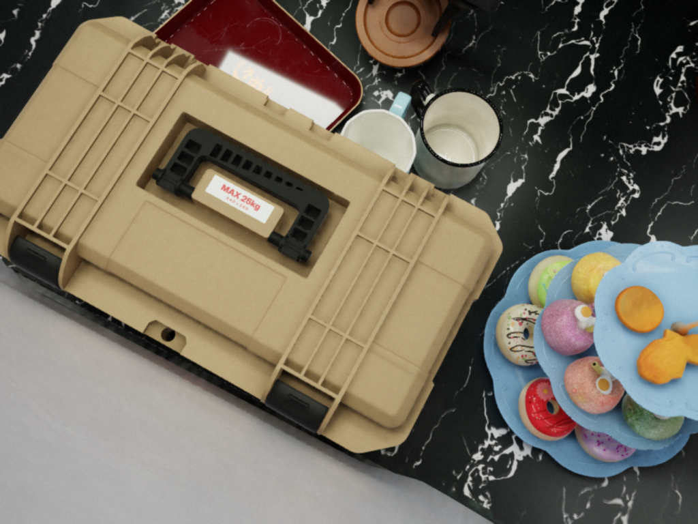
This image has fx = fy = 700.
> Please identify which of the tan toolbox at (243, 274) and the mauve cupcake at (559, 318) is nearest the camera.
the tan toolbox
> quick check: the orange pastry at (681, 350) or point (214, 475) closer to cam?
point (214, 475)
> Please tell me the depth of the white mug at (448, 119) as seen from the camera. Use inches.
32.6 inches
